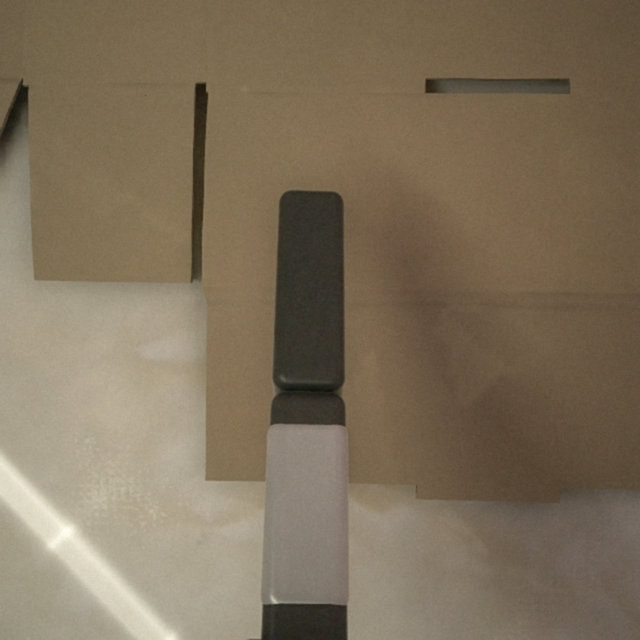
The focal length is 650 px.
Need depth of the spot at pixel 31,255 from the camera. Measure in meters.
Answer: 0.178
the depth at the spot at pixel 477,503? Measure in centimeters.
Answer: 17.1
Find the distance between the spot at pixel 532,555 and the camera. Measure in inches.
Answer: 6.7
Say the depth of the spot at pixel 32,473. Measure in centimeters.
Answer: 17.4
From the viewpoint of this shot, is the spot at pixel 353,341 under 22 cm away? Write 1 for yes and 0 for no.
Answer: 1
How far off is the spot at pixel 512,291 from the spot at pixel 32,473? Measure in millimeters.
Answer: 135
